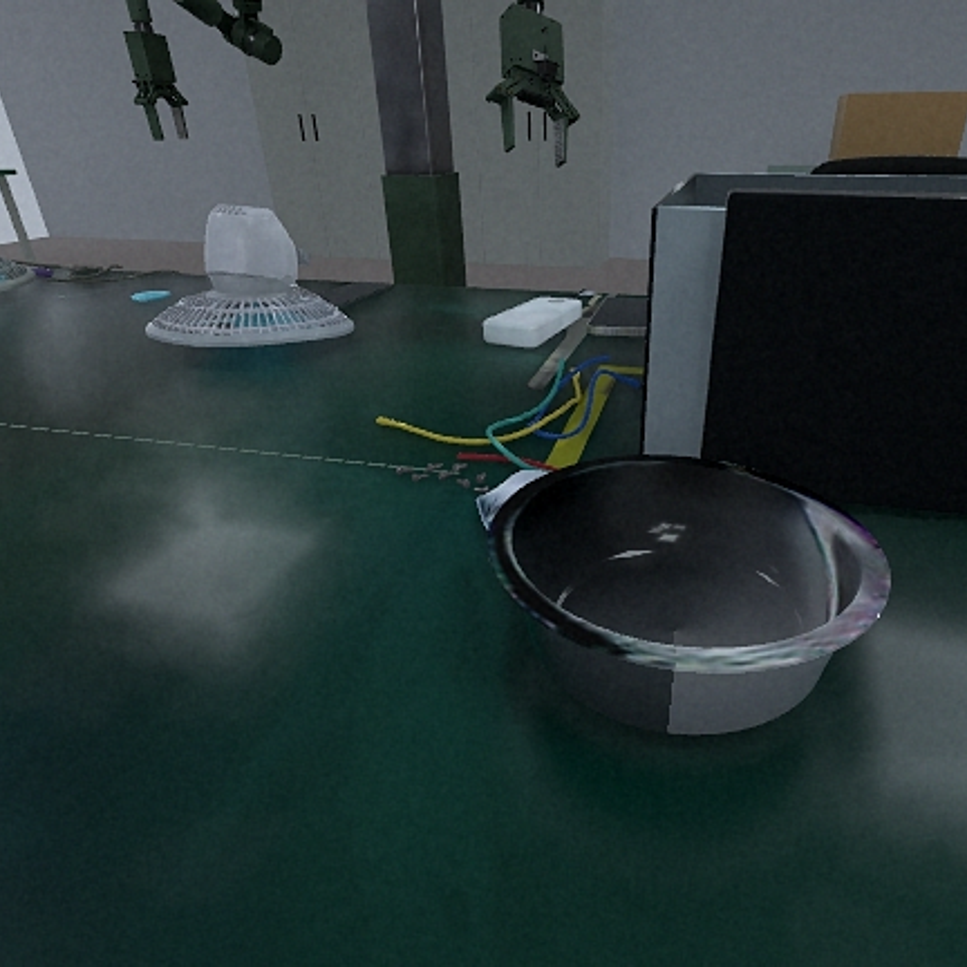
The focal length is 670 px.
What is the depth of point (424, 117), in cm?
147.9
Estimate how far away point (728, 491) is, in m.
0.38
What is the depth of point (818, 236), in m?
0.38
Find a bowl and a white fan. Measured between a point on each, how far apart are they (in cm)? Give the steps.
Bowl: at (645, 585), depth ≈ 37.5 cm
White fan: at (260, 267), depth ≈ 74.9 cm
Gap across the image ≈ 48.1 cm
Depth gap = 74.9 - 37.5 = 37.4 cm
Straight-line distance = √(gap across the image² + depth gap²) = √(48.1² + 37.4²) = 60.9 cm
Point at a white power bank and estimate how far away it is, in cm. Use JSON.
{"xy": [504, 325], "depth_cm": 77.6}
